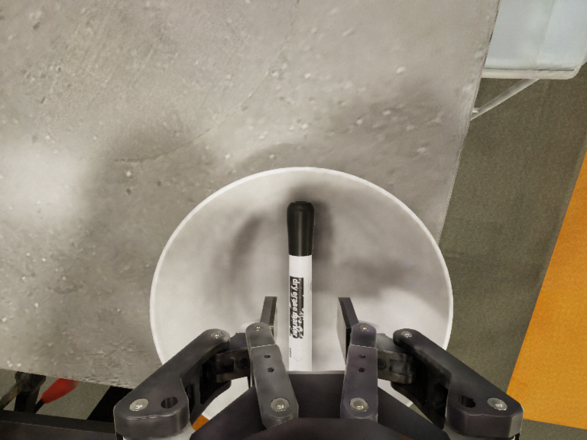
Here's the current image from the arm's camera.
est. distance pixel (35, 251) to the marker at (299, 298):
20.1 cm
pixel (111, 69) depth value:
23.5 cm
the marker at (299, 298) observed depth:
23.0 cm
pixel (35, 251) range from camera:
26.0 cm
